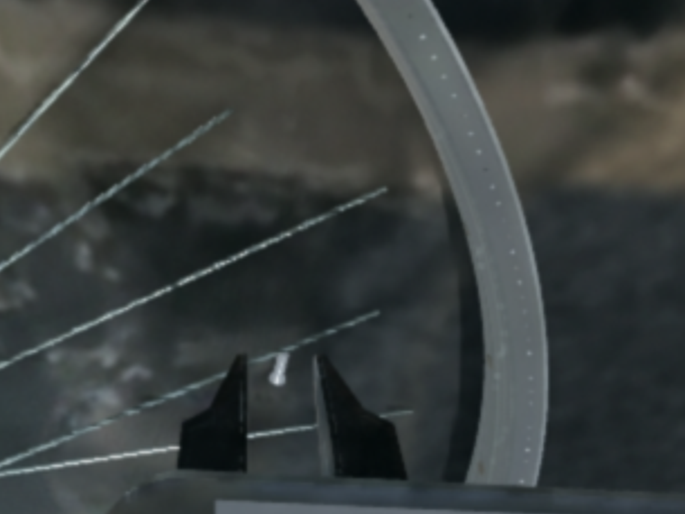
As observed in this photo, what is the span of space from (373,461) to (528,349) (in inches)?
3.47

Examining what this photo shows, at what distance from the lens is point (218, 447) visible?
5.51 inches

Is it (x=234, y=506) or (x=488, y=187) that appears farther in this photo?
(x=488, y=187)

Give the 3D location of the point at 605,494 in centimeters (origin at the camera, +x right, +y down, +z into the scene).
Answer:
(1.5, 1.4, 4.8)

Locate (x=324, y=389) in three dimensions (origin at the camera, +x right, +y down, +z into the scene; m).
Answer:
(-0.004, 0.027, 0.162)

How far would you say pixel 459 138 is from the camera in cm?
17.4

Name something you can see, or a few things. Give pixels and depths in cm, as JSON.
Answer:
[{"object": "silver spoked bicycle wheel", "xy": [391, 19], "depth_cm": 15.6}]

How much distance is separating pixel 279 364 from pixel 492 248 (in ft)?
0.359

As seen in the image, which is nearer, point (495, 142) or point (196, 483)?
point (196, 483)

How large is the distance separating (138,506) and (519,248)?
0.164 meters

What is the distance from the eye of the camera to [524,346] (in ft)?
0.706

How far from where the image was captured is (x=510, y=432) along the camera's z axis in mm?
237

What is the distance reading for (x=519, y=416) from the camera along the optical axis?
0.232 m

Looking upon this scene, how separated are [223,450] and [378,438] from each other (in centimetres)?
2.9

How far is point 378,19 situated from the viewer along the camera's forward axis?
158mm

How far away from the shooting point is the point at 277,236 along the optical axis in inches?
9.77

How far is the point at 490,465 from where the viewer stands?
25.7 centimetres
